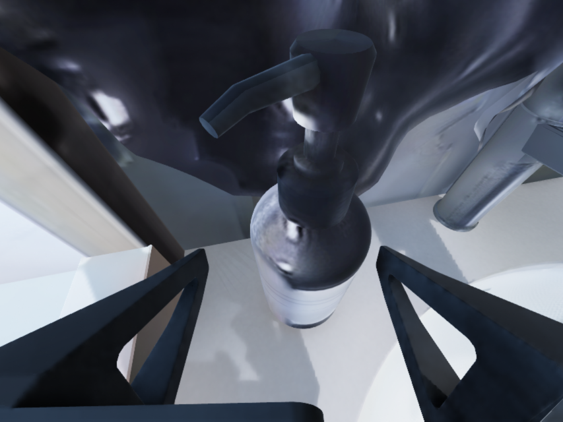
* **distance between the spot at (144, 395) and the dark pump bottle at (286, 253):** 71 millimeters
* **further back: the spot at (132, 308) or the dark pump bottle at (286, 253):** The dark pump bottle at (286, 253)
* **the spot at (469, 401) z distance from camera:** 61 millimeters
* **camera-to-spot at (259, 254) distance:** 103 millimeters
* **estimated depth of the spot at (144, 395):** 84 millimeters
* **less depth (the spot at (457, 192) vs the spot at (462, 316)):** The spot at (462, 316)
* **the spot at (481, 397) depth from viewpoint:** 58 millimeters
